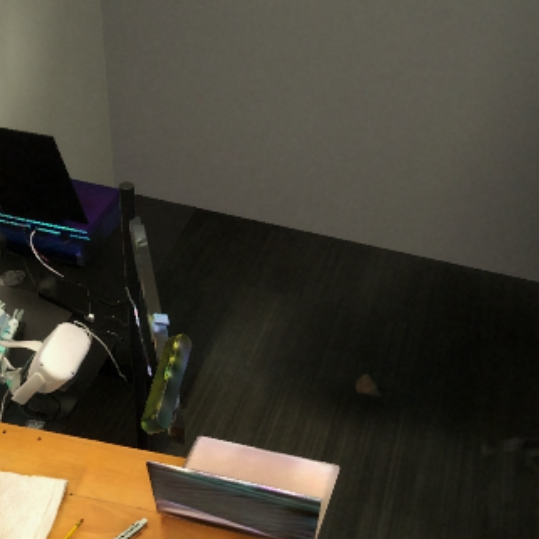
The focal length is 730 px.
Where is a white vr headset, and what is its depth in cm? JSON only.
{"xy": [54, 363], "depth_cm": 161.0}
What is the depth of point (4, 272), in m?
2.164
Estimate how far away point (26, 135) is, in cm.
202.6
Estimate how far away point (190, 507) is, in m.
1.361
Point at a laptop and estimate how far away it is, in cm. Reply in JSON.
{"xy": [271, 514], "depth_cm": 129.8}
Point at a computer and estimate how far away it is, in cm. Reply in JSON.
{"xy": [39, 183], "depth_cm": 211.9}
